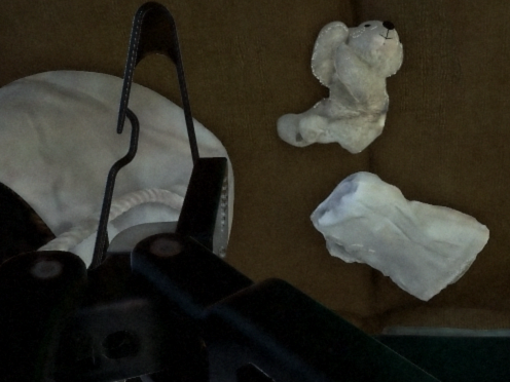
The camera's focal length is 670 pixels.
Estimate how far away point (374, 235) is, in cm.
81.7
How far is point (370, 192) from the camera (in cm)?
79.7
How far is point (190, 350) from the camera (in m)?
0.117
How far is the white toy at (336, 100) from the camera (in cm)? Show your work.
True span ≈ 14.5 cm
Edge pixels: (324, 143), (359, 24)
Apparent span = √((359 − 324)² + (143 − 24)²) = 124 px
Depth = focal length × true span / apparent span = 670 × 14.5 / 124 = 78.3 cm
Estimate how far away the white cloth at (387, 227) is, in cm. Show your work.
True span ≈ 19.8 cm
Edge pixels: (327, 198), (468, 268)
Apparent span = √((468 − 327)² + (268 − 198)²) = 157 px
Depth = focal length × true span / apparent span = 670 × 19.8 / 157 = 84.5 cm
